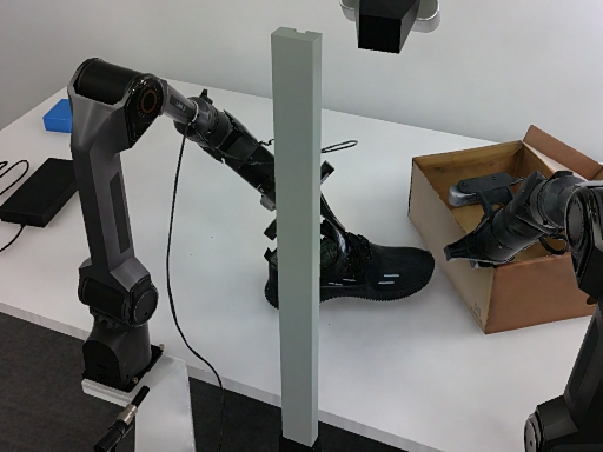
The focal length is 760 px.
Of the black shoe at pixel column 380, row 265 and the laptop charger at pixel column 20, row 207, the one in front from the camera's view is the black shoe.
The distance from the camera to the surface at column 497, row 12 comes out to 1.45 metres.
The z-distance from the camera to the surface at column 80, row 234 is 1.37 metres.
Relative to the camera, the surface at column 8, row 347 is deeper than the surface at column 284, row 310 by 1.39 metres.
The surface at column 17, row 331 sits 2.24 metres from the camera.
The range from the camera to the surface at column 5, row 366 is 2.13 metres.
From where the picture was taken, the surface at column 352, row 333 is about 1.16 metres away.
Going straight from the laptop charger at pixel column 20, row 207 to the black shoe at pixel column 380, row 265 covers 0.67 metres.
